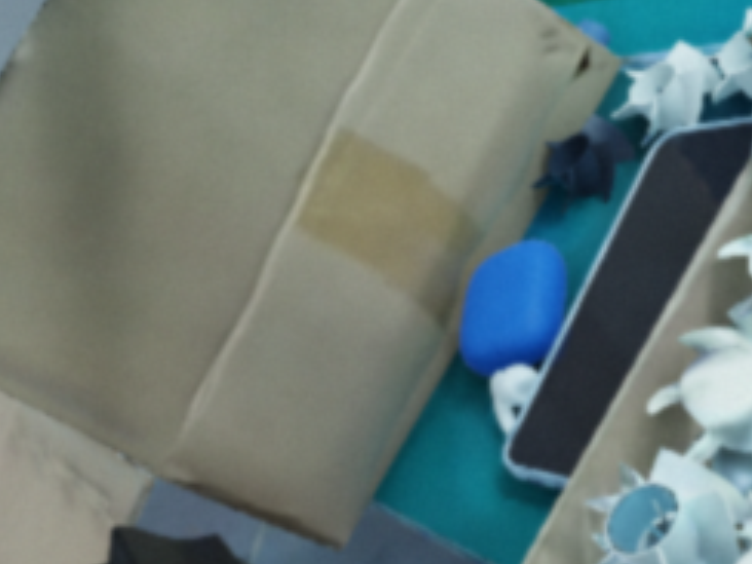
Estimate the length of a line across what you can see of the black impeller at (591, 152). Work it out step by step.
True size ≈ 3.6 cm
Edge pixels: (564, 187), (613, 126)
Size in pixels = √((613 - 564)² + (187 - 126)²) = 78 px
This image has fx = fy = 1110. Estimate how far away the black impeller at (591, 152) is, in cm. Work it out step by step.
Distance = focal length × true size / size in pixels = 1110 × 3.6 / 78 = 51.2 cm
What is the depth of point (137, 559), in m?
0.342
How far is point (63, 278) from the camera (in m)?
0.444
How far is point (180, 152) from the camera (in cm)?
45.8
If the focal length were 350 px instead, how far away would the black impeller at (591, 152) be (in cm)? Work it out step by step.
Distance = focal length × true size / size in pixels = 350 × 3.6 / 78 = 16.2 cm
